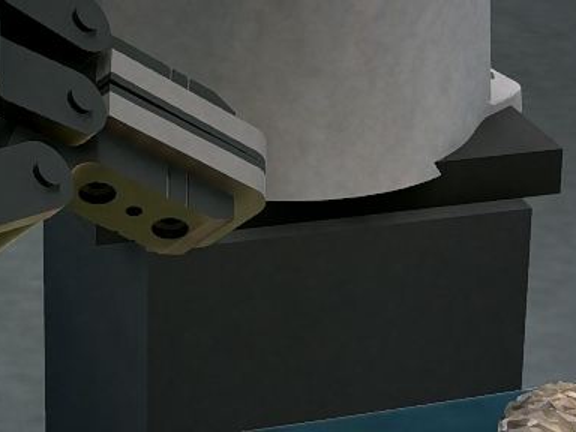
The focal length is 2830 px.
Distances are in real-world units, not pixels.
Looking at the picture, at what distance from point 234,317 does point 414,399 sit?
7.9cm

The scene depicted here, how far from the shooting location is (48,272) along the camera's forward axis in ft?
3.560

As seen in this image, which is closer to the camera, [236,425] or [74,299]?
[236,425]

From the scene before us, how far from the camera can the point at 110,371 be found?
1.011 meters

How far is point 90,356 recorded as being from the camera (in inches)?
40.80

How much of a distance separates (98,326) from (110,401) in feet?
0.090

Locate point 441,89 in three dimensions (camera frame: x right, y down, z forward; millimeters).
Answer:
(53, -44, 986)

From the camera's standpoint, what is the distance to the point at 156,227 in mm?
488

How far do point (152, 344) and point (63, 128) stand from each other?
50.2 centimetres

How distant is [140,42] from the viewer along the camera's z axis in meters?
0.963

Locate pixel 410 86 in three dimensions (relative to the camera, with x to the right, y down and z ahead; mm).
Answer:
(42, -44, 971)

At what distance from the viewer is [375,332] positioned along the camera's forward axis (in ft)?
3.240

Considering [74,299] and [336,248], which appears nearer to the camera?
[336,248]

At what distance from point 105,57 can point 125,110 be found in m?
0.011

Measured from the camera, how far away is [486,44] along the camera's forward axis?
1020 millimetres

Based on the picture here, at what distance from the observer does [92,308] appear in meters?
1.027

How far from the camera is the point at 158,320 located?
957 mm

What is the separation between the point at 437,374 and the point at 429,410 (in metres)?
0.167

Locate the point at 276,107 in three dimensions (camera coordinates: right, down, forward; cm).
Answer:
(-0.4, -3.7, 95.4)

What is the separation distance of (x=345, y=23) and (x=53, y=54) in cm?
48.2
